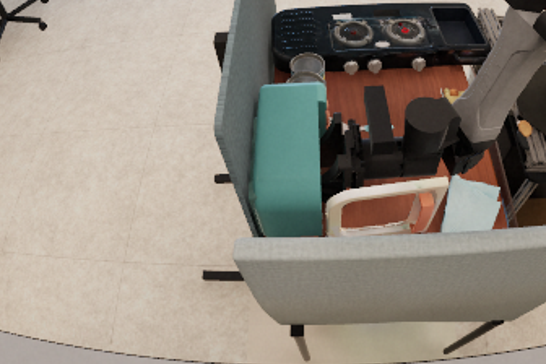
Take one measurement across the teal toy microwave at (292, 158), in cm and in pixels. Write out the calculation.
Actual span ≈ 9.0 cm
Endpoints: (252, 156), (319, 160)
Span in pixels = √((319 - 252)² + (160 - 156)²) = 67 px
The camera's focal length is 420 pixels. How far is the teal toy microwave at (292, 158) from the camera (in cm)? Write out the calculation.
Depth = focal length · actual span / span in pixels = 420 · 9.0 / 67 = 56.4 cm
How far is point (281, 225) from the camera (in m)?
0.584
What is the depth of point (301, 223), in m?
0.579
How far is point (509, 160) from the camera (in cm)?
102.6
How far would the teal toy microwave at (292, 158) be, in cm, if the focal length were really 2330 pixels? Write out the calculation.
Depth = focal length · actual span / span in pixels = 2330 · 9.0 / 67 = 313.0 cm
